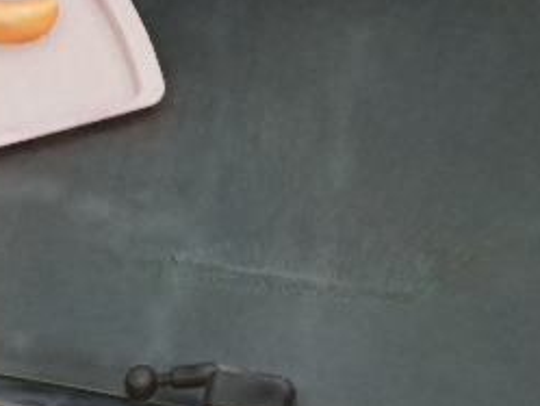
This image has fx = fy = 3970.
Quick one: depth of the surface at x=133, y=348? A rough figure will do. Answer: About 2.2 meters.
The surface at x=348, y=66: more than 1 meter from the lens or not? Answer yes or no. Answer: Yes.
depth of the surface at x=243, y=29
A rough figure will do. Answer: I'd estimate 2.3 meters.
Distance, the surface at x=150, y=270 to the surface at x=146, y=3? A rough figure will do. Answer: approx 0.2 meters
